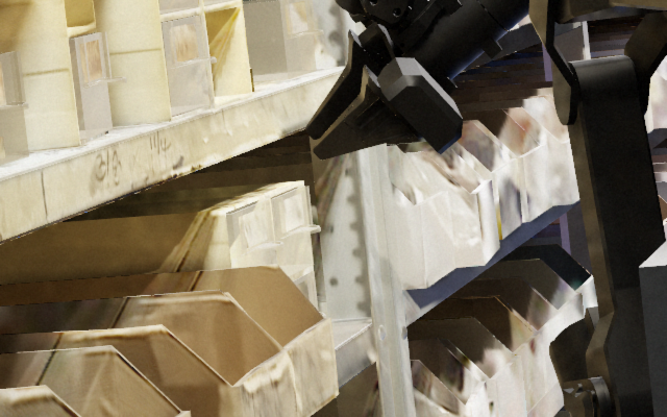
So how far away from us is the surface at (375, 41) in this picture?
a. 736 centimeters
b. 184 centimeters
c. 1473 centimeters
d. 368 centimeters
b
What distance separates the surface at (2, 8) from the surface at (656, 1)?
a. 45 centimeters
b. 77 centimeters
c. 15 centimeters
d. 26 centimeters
a
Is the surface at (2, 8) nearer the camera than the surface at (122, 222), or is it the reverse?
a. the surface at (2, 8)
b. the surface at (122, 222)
a
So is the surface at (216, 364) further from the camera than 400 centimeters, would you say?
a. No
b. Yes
a
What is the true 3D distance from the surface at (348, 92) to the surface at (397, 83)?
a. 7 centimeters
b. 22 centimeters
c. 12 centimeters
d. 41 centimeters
c
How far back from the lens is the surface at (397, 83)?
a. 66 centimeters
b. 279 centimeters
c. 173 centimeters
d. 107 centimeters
c
